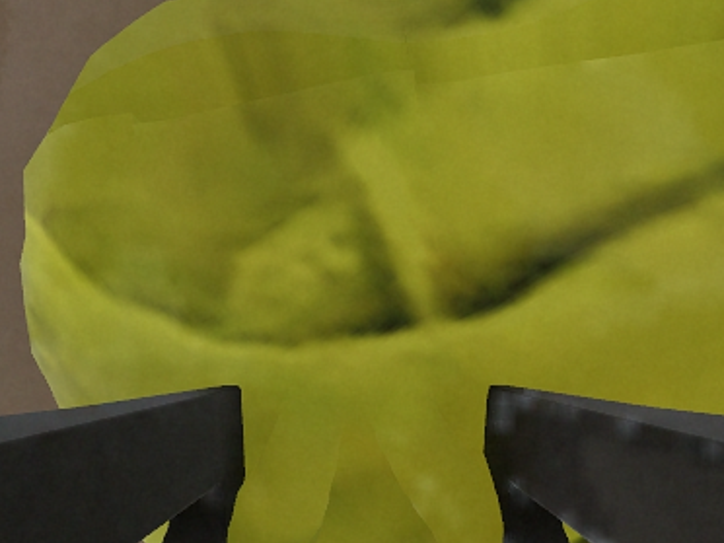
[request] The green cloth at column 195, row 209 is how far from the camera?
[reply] In camera coordinates, the green cloth at column 195, row 209 has a depth of 7.5 centimeters.
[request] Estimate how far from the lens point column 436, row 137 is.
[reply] The camera's distance to point column 436, row 137 comes out to 7.8 centimeters.
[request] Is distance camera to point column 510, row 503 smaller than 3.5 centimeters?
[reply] nope
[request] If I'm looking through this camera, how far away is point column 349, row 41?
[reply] The camera depth at point column 349, row 41 is 8.0 centimeters.
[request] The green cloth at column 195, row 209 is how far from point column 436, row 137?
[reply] Between point column 436, row 137 and the green cloth at column 195, row 209, the distance is 2.9 centimeters.
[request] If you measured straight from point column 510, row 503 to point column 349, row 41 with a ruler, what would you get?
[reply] The distance of point column 510, row 503 from point column 349, row 41 is about 5.6 centimeters.
